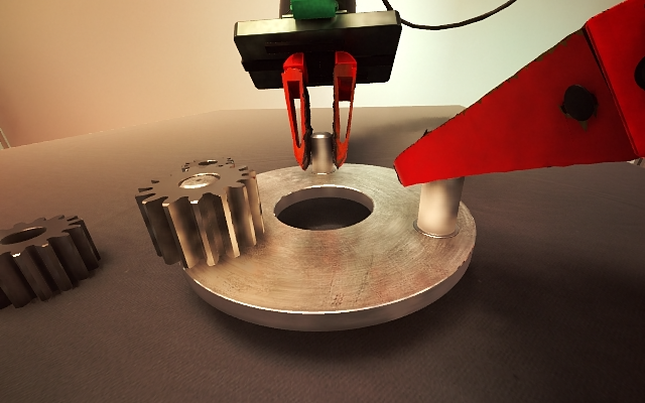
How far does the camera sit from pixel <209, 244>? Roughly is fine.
Roughly 0.09 metres
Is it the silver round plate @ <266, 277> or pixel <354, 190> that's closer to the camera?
The silver round plate @ <266, 277>
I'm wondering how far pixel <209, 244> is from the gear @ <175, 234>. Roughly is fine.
Roughly 0.01 metres
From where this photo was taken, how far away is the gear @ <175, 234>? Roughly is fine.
Roughly 0.09 metres
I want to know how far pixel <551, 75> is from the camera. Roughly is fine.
Roughly 0.05 metres
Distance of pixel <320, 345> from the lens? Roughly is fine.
Roughly 0.09 metres
